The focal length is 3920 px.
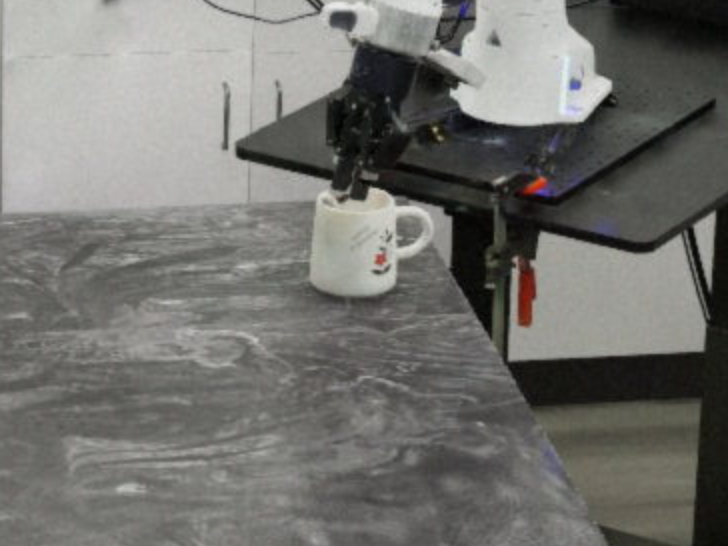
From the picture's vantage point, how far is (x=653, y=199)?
15.861 ft

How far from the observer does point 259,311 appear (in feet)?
14.602

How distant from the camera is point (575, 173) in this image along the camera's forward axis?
191.91 inches

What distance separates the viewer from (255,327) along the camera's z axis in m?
4.407

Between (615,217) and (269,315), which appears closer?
(269,315)

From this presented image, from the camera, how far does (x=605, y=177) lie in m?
4.902

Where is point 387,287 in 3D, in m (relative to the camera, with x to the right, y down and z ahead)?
(0.026, 0.016, 4.505)

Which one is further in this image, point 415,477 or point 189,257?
point 189,257

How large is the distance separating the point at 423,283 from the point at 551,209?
1.008 ft

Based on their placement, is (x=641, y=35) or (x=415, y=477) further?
(x=641, y=35)

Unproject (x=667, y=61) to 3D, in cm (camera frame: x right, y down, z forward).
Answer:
(41.2, -28.8, 532.6)

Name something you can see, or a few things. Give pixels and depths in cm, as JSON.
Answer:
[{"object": "white mug", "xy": [367, 239], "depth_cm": 446.8}]

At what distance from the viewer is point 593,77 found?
16.478 feet

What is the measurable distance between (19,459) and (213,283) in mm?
530

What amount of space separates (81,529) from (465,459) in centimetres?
43.6

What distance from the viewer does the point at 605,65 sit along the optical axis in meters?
5.304

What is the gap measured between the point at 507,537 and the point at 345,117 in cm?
75.6

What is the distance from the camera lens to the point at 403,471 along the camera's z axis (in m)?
4.071
